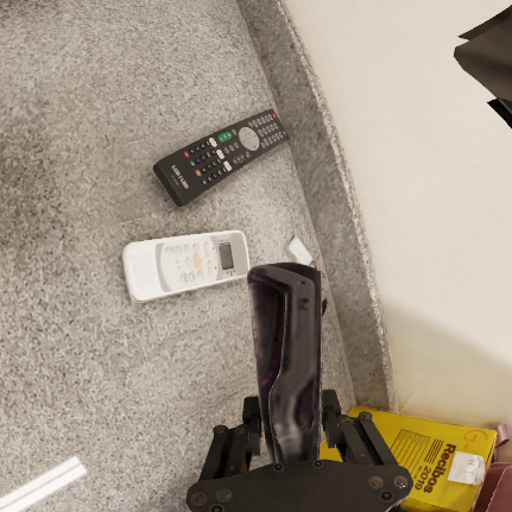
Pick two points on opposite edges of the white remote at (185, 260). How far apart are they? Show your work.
Physical size: about 5.2 cm
Edge pixels: (181, 236), (190, 290)
Apparent size = sqrt((190 - 181)^2 + (290 - 236)^2) = 55 px
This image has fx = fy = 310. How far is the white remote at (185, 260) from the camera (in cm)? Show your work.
Depth = focal length * physical size / apparent size = 310 * 5.2 / 55 = 29.3 cm
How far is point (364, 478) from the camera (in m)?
0.10
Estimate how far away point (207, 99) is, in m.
0.31
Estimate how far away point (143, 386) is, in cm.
26.7
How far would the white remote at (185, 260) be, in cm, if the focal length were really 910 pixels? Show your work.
Depth = focal length * physical size / apparent size = 910 * 5.2 / 55 = 86.0 cm
